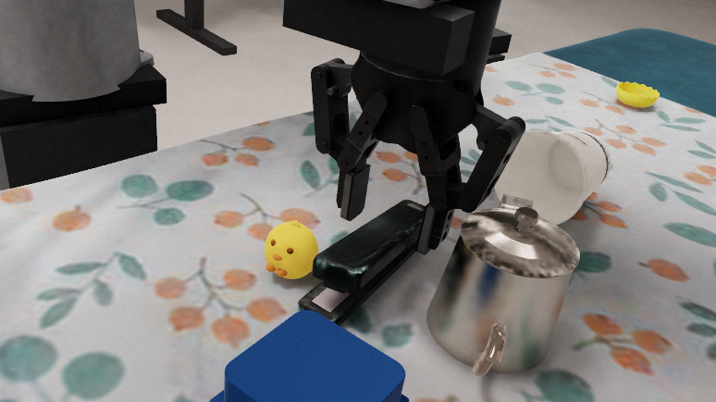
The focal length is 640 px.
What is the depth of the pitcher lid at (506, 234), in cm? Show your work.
Real size ≈ 6.4 cm
Edges: (468, 215), (574, 268)
Size in the image = sqrt((574 - 468)^2 + (268 - 215)^2) = 119 px
Depth = focal length * real size / size in the image = 640 * 6.4 / 119 = 34.4 cm
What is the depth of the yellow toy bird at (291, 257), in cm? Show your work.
Real size ≈ 3.6 cm
Edges: (291, 222), (291, 279)
Size in the image = 279 - 222 = 57 px
Depth = focal length * real size / size in the image = 640 * 3.6 / 57 = 40.4 cm
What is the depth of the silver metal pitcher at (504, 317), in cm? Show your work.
Real size ≈ 7.0 cm
Edges: (433, 294), (553, 333)
Size in the image = sqrt((553 - 433)^2 + (333 - 294)^2) = 126 px
Depth = focal length * real size / size in the image = 640 * 7.0 / 126 = 35.6 cm
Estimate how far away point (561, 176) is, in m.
0.565
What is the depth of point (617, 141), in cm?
66.4
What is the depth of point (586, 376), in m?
0.370
